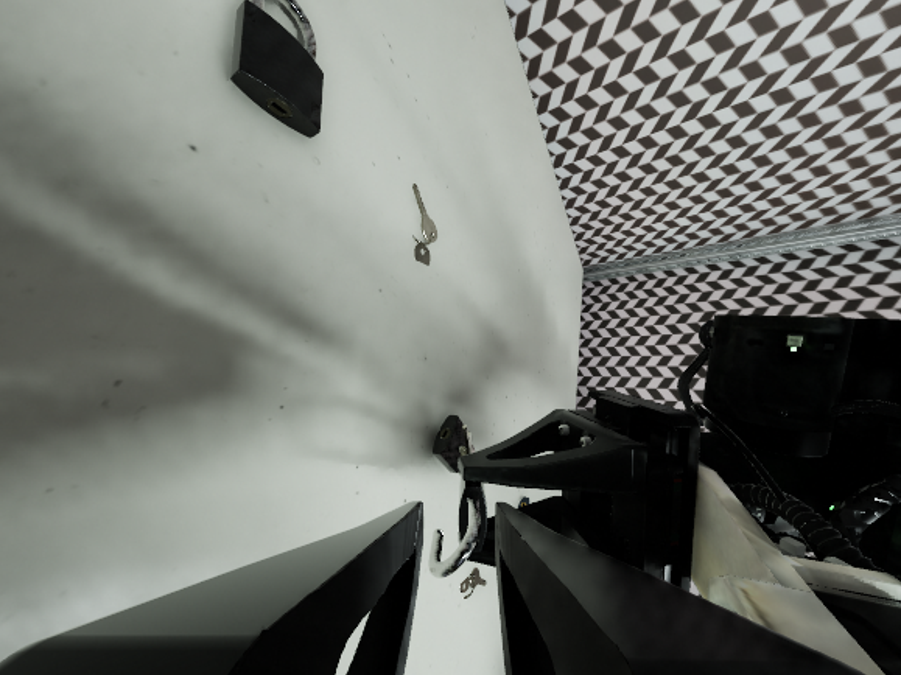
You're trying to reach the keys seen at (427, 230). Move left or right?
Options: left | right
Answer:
left
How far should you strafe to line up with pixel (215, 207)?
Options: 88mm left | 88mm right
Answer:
88mm left
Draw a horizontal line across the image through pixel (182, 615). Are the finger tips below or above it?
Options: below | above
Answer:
above
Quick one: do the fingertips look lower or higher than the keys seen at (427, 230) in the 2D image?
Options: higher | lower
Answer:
lower
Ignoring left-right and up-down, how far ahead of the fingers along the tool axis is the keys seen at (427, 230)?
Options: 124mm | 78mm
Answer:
124mm
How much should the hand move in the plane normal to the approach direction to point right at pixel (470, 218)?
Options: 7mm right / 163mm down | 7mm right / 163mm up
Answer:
7mm right / 163mm up
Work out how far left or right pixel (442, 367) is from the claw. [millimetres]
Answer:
15mm left.
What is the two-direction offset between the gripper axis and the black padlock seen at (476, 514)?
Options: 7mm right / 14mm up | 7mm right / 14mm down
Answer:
7mm right / 14mm down
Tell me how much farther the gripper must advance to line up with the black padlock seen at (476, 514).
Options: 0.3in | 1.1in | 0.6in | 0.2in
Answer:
1.1in
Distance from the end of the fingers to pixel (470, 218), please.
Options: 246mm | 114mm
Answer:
246mm
